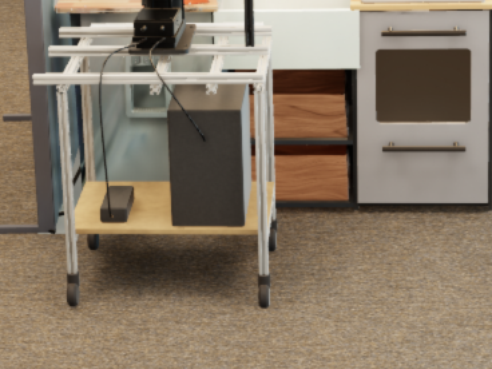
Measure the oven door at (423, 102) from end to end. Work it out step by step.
Physical span ~ 48.3 cm
Edge pixels: (423, 10), (423, 202)
Span in the image = 202 - 10 = 192 px
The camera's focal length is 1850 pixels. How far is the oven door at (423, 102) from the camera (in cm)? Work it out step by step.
Depth = focal length * physical span / span in the image = 1850 * 48.3 / 192 = 465.4 cm
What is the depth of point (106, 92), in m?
4.530
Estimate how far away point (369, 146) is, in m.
4.480
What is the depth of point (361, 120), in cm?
446.4
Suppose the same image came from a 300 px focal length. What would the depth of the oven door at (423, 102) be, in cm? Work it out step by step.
Depth = focal length * physical span / span in the image = 300 * 48.3 / 192 = 75.5 cm
